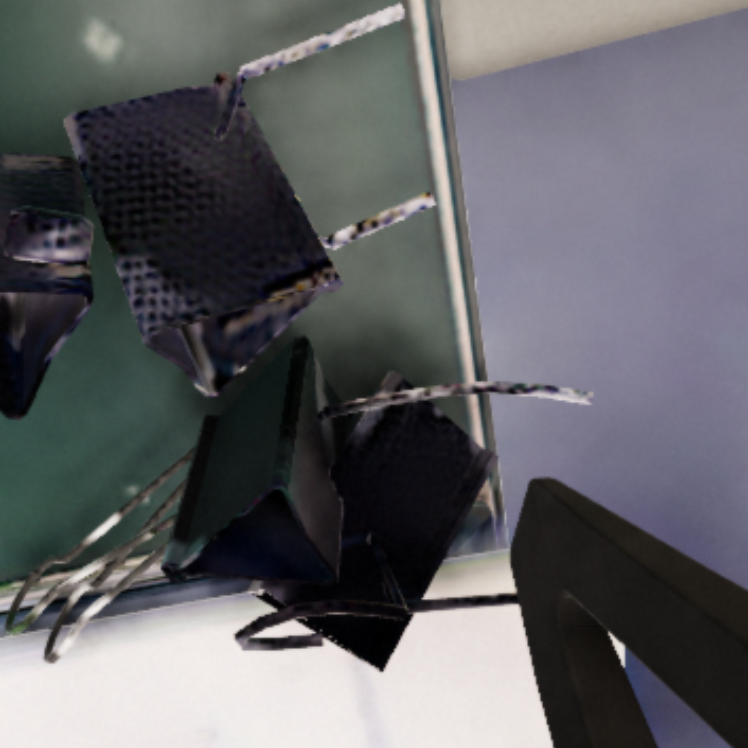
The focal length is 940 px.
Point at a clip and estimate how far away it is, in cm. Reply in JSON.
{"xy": [306, 518], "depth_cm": 16.5}
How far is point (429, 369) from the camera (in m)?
0.206
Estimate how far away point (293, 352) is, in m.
0.195
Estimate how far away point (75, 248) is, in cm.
13.6
